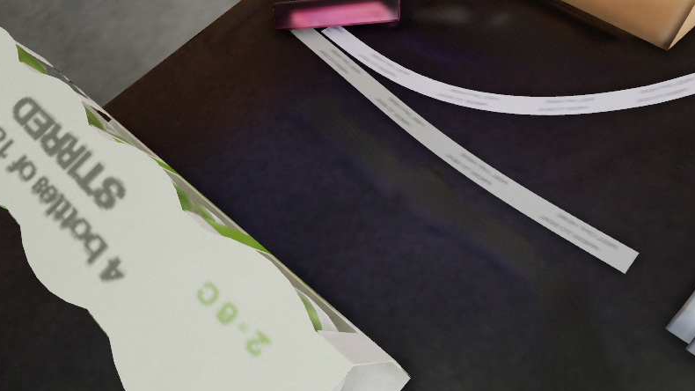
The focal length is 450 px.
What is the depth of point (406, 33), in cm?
30.6
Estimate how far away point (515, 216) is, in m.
0.236
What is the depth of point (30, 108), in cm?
18.5
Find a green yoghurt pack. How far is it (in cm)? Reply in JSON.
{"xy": [223, 335], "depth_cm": 12.8}
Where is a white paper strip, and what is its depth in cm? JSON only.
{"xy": [675, 85], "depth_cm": 24.8}
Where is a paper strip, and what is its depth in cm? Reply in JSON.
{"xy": [612, 249], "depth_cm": 21.7}
